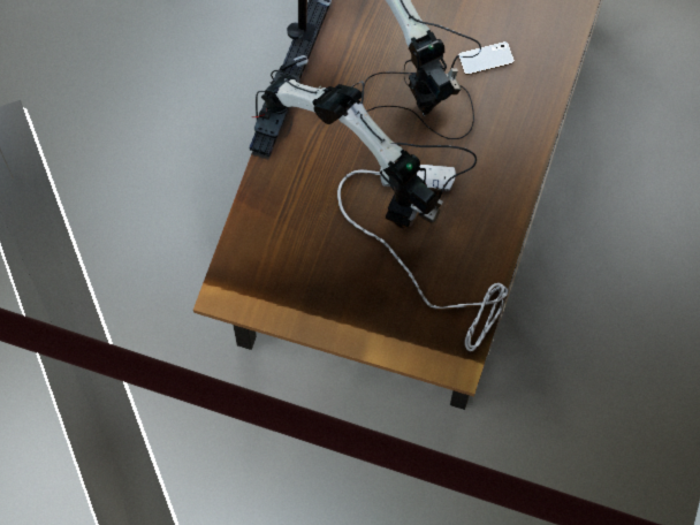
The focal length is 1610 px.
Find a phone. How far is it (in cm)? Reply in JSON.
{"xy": [491, 56], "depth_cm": 461.6}
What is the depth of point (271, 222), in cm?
442.9
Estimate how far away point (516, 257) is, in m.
4.415
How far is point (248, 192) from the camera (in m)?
4.458
